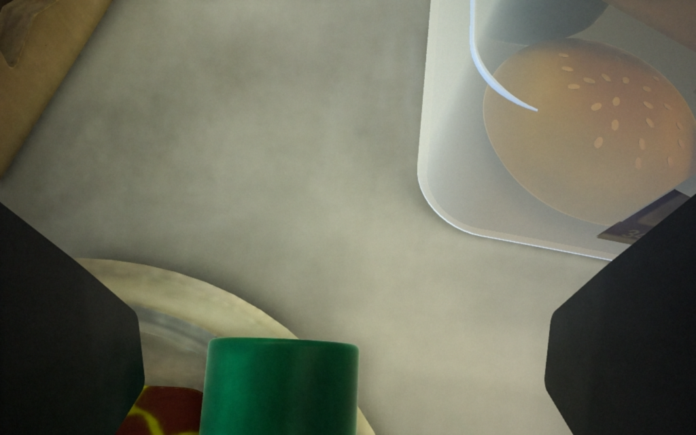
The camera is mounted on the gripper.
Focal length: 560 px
### Answer this for the image: the spot at (114, 419) closer to the camera than the spot at (146, 338)? Yes or no?
Yes

### Could you check which is nearer to the camera, the spot at (62, 59) or the spot at (201, 319)?
The spot at (201, 319)

### I need to know: is the spot at (211, 351) over 140 millimeters from the camera? Yes or no?
No

### Determine the distance from the spot at (114, 419) to the spot at (181, 280). Measure in millimeters.
61 millimeters

### Judging from the image, how far is the spot at (211, 351) from the spot at (201, 319)? Measure in millimeters.
23 millimeters

### How far from the camera would you say the spot at (181, 280) is? Measure in millimeters.
129 millimeters

### What's the distance to the spot at (158, 368) from the camera position? Measure in millimeters.
128 millimeters

